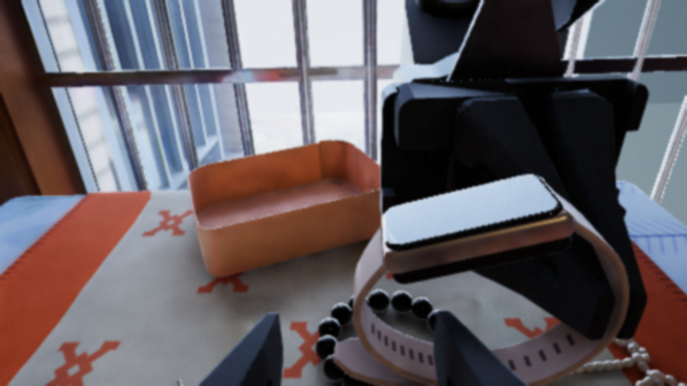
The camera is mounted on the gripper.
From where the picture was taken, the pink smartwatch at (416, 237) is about 10 cm away.
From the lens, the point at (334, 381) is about 26 cm away.
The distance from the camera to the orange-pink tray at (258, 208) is 46 cm.
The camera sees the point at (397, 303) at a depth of 31 cm.
